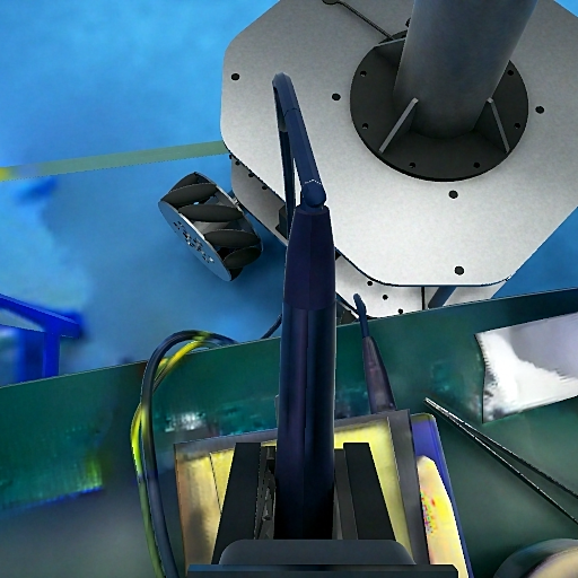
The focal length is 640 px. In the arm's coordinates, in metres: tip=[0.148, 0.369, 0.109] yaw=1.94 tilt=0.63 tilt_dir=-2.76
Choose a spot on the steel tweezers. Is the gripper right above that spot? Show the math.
Steel tweezers: at (454, 420)
Going straight down, the gripper lands at: (299, 495)
Gap right in the image ≈ 0.087 m
Gap up in the image ≈ 0.041 m
Image right, in the arm's axes = (cos(yaw), sin(yaw)) = (cos(1.94), sin(1.94)) = (-0.361, 0.933)
Image up, in the arm's axes = (-sin(yaw), cos(yaw)) = (-0.933, -0.361)
Move = gap right × image right + gap up × image up = 0.087 × (-0.361, 0.933) + 0.041 × (-0.933, -0.361) = (-0.070, 0.066) m
New position = tip + move = (0.148, 0.369) + (-0.070, 0.066) = (0.078, 0.435) m
Length of the move = √((-0.070)² + 0.066²) = 0.096 m
Lined up (within 0.02 m)? 0.096 ≥ 0.02, so no
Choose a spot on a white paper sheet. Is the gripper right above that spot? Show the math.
White paper sheet: at (526, 384)
Going straight down, the gripper lands at: (299, 495)
Gap right in the image ≈ 0.129 m
Gap up in the image ≈ 0.062 m
Image right, in the arm's axes = (cos(yaw), sin(yaw)) = (cos(1.94), sin(1.94)) = (-0.361, 0.933)
Image up, in the arm's axes = (-sin(yaw), cos(yaw)) = (-0.933, -0.361)
Move = gap right × image right + gap up × image up = 0.129 × (-0.361, 0.933) + 0.062 × (-0.933, -0.361) = (-0.104, 0.098) m
New position = tip + move = (0.148, 0.369) + (-0.104, 0.098) = (0.044, 0.467) m
Length of the move = √((-0.104)² + 0.098²) = 0.143 m
Lined up (within 0.02 m)? 0.143 ≥ 0.02, so no
